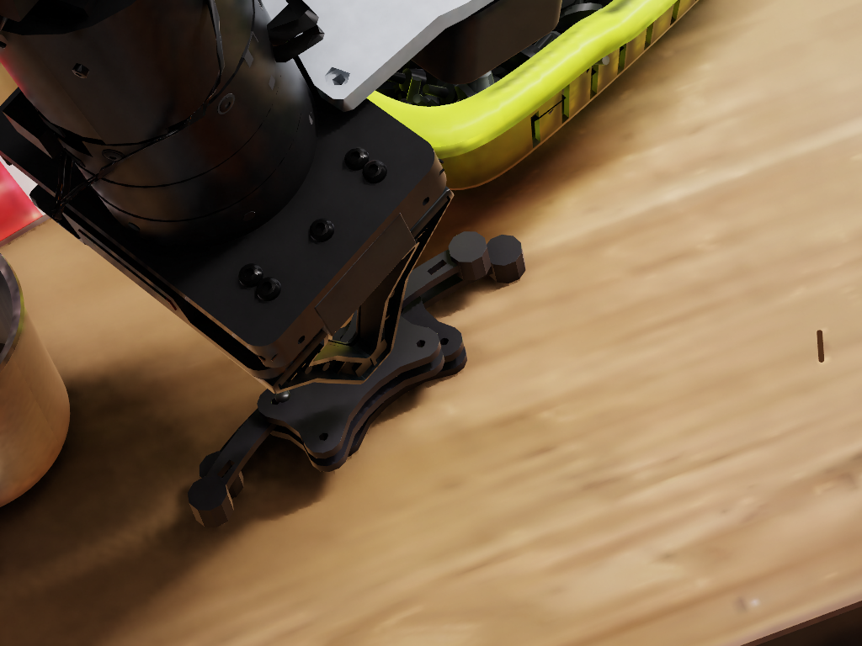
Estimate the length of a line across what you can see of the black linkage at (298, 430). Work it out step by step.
Physical size ≈ 8.0 cm
Edges: (188, 491), (442, 351)
Apparent size = √((442 − 188)² + (491 − 351)²) = 290 px
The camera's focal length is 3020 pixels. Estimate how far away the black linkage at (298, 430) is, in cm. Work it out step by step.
Distance = focal length × physical size / apparent size = 3020 × 8.0 / 290 = 83.3 cm
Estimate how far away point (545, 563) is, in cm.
81.3
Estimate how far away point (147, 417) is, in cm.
86.0
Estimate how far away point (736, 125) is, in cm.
88.8
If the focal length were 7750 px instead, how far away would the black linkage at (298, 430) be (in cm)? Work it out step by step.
Distance = focal length × physical size / apparent size = 7750 × 8.0 / 290 = 213.8 cm
